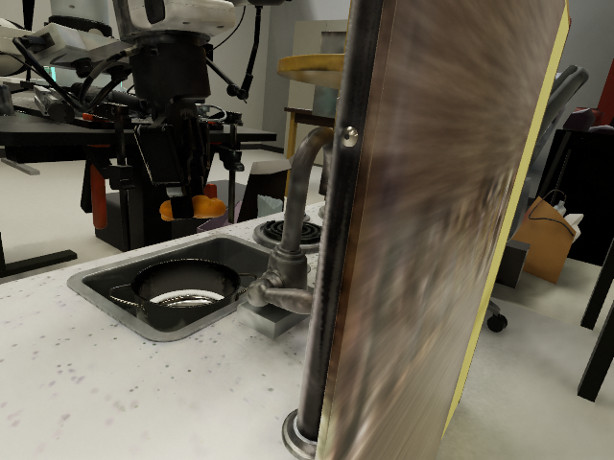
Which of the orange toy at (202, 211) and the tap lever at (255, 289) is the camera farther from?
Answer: orange toy
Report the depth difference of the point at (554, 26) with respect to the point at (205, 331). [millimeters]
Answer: 181
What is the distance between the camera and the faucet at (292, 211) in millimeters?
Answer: 364
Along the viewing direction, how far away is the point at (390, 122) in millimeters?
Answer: 169
